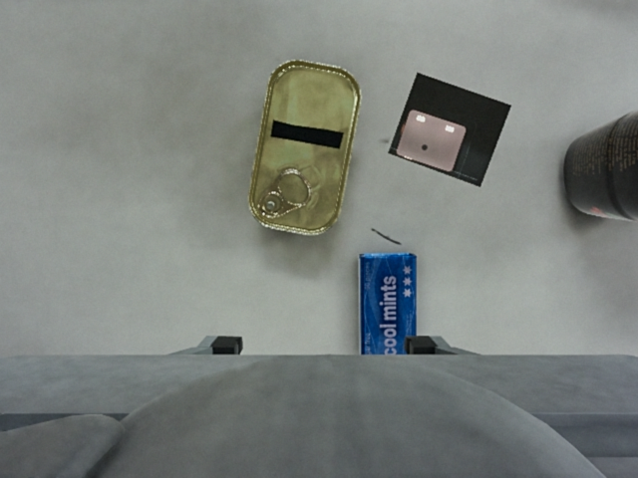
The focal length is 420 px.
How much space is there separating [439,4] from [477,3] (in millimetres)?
26

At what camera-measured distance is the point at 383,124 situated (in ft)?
0.972

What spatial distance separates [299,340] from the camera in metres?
0.307

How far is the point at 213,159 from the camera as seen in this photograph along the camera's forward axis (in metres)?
0.299

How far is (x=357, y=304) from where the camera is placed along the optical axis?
305mm

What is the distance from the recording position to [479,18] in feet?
0.955

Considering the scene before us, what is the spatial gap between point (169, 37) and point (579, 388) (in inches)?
12.17

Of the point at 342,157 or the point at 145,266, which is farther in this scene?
the point at 145,266

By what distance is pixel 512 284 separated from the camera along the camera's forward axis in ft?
0.995

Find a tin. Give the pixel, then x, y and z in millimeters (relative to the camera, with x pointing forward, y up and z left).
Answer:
[315, 158], at (251, 48, 2)

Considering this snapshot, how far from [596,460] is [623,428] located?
0.022 metres

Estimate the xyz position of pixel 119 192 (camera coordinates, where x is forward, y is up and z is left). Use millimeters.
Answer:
(301, 33, 142)

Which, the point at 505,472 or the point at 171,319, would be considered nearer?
the point at 505,472

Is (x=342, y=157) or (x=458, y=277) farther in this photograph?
(x=458, y=277)

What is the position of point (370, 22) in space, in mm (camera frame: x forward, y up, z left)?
(292, 150, -36)

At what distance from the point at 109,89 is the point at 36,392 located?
0.255 metres

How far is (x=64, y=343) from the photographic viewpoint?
0.309 metres

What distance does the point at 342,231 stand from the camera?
0.990 feet
